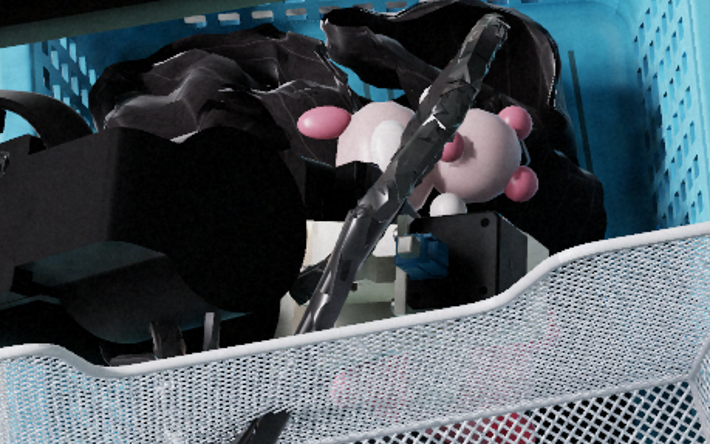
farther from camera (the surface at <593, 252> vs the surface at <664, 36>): The surface at <664, 36>.
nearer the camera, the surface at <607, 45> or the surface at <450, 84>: The surface at <450, 84>.
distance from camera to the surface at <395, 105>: 1.37m.
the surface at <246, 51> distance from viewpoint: 1.45m.
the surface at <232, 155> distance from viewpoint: 1.17m.
